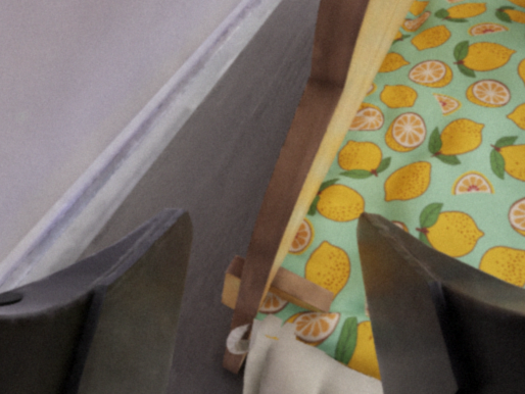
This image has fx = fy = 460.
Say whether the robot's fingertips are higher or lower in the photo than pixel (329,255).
Higher.
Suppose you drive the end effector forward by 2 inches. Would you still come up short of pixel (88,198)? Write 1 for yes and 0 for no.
1
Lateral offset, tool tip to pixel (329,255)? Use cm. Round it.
2 centimeters right.
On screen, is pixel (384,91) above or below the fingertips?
Above.
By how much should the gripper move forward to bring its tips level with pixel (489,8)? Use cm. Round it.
About 16 centimeters.
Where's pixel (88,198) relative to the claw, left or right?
Left.
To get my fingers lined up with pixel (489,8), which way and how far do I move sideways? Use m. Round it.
0.12 meters right.
